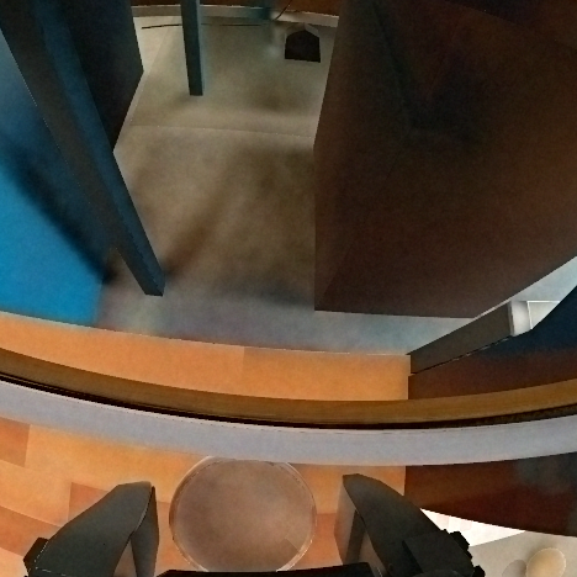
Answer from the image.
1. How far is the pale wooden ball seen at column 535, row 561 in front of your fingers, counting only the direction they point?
It's 9.0 centimeters.
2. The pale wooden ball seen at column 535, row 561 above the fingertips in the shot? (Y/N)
N.
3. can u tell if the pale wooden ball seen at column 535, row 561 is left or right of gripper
Right, judging by the image.
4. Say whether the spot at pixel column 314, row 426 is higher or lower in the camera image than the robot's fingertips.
In the camera image, the spot at pixel column 314, row 426 appears higher than the robot's fingertips.
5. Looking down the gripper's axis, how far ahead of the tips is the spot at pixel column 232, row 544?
1.1 centimeters or so.
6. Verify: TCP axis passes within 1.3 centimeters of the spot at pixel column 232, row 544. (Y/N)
N
